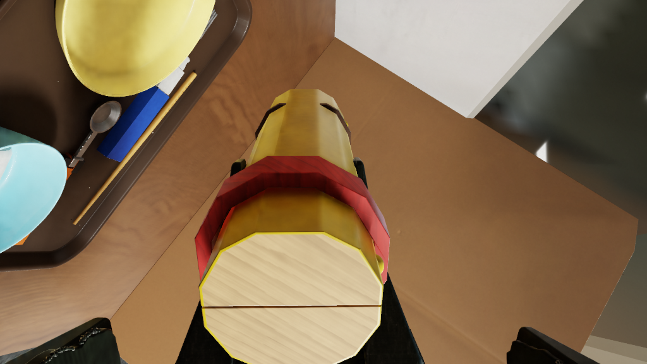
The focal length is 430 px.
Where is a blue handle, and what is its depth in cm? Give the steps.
Location: (125, 127)
Edge pixels: (107, 157), (158, 88)
Size in the image = √((158 − 107)² + (157 − 88)²) = 86 px
Actual size ≈ 9.6 cm
Depth = focal length × actual size / size in the image = 430 × 9.6 / 86 = 48.0 cm
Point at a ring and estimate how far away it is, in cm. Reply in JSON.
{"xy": [328, 179], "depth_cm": 10.8}
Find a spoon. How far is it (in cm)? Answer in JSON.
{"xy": [113, 111], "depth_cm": 46.1}
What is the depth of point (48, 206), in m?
0.397
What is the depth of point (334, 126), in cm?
17.9
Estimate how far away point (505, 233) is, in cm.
87.2
